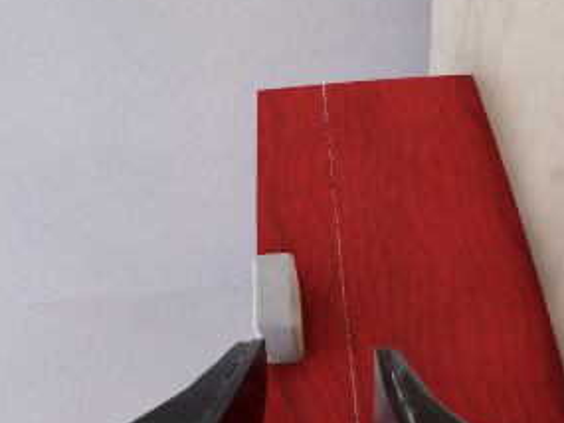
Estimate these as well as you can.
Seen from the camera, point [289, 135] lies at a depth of 0.245 m.
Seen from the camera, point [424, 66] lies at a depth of 0.419 m.
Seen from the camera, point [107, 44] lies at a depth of 0.402 m.
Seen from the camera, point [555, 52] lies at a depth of 0.161 m.
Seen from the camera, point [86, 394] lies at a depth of 0.532 m.
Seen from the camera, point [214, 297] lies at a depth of 0.586 m.
